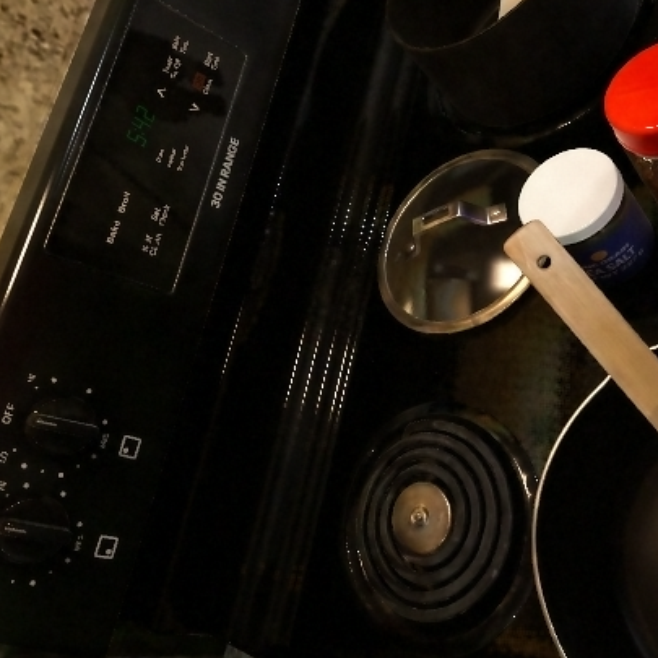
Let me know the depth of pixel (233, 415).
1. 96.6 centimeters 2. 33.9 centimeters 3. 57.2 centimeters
3

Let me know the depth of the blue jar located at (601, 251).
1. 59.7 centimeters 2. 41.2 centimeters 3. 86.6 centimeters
2

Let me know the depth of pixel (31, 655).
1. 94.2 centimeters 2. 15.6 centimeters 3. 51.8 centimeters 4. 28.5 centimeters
3

